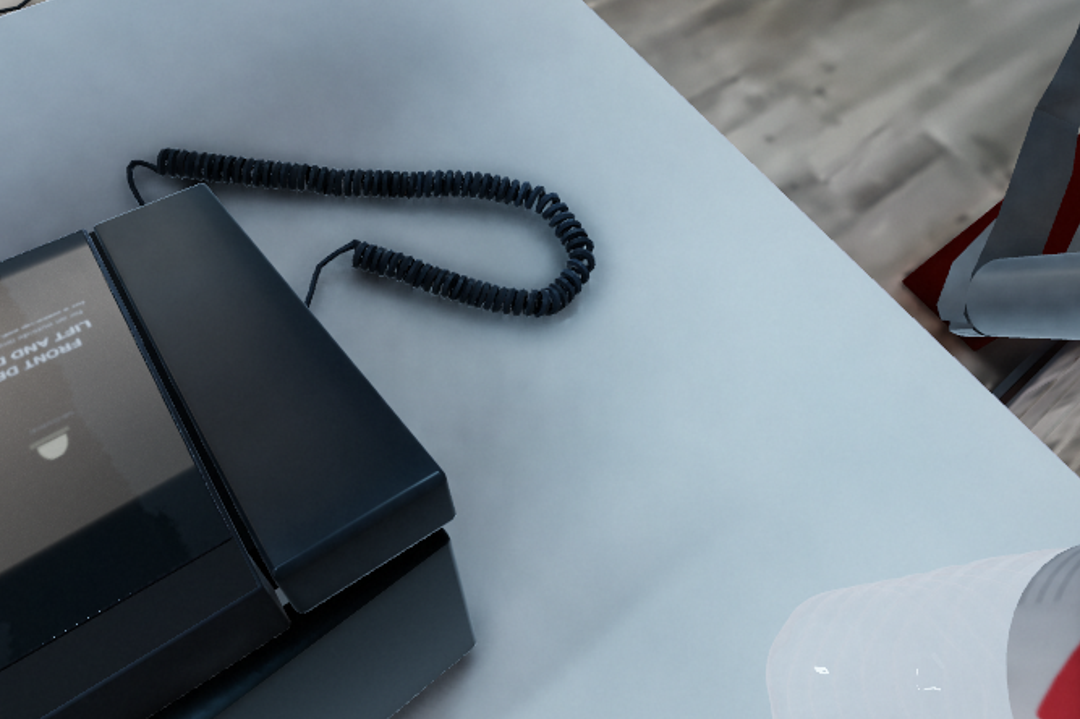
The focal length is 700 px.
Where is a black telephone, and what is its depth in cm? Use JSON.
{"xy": [339, 510], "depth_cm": 16.2}
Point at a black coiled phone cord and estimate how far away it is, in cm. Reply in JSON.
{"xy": [478, 290], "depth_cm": 29.4}
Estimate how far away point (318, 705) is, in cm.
18.9
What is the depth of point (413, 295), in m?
0.30
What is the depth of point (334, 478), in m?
0.17
